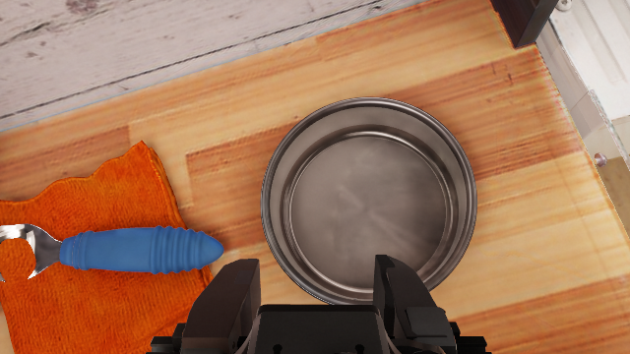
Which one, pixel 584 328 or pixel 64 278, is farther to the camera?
pixel 64 278

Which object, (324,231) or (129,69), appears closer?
(324,231)

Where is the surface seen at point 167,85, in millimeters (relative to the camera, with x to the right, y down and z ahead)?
(-89, -56, 267)

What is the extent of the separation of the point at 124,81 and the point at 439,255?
200mm

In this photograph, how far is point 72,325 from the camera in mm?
226

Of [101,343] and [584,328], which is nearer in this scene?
[584,328]

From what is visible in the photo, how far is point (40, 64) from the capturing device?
0.746 feet

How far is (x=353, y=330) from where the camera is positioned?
0.090 m

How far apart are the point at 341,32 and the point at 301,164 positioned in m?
0.084

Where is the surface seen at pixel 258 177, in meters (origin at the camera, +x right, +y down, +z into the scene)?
(-0.031, 0.000, 0.242)

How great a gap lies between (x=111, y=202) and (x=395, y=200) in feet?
0.505

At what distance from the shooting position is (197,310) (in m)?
0.131

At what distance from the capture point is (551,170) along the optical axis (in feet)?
0.722

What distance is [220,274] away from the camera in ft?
0.503

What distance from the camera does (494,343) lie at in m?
0.202

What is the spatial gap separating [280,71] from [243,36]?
1.10 inches

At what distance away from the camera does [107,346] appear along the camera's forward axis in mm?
220
